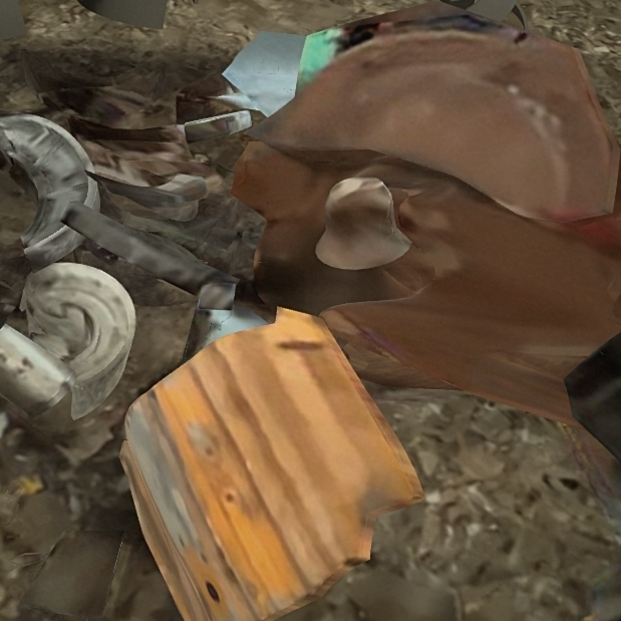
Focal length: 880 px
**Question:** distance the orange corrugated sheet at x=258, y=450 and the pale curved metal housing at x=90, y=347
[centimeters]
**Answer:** Approximately 21.6 cm

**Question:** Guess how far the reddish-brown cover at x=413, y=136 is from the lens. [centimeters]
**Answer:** Approximately 57.7 cm

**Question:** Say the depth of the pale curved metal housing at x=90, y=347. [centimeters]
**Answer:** Approximately 58.7 cm

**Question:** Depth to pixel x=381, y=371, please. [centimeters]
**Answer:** Approximately 57.8 cm

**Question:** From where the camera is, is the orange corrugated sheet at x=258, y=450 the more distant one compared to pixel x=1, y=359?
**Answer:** No

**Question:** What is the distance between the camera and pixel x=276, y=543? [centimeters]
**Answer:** Approximately 40.5 cm

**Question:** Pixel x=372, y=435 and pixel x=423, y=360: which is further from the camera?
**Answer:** Pixel x=423, y=360

